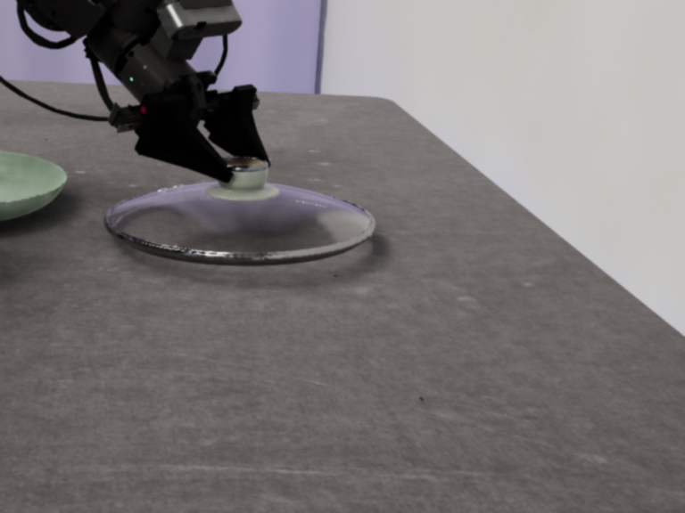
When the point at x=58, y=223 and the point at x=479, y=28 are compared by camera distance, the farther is the point at x=479, y=28.
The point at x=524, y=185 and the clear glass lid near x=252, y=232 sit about 421 mm from each other.
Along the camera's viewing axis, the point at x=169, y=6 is 921 mm out.
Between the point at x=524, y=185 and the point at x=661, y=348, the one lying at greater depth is the point at x=524, y=185.
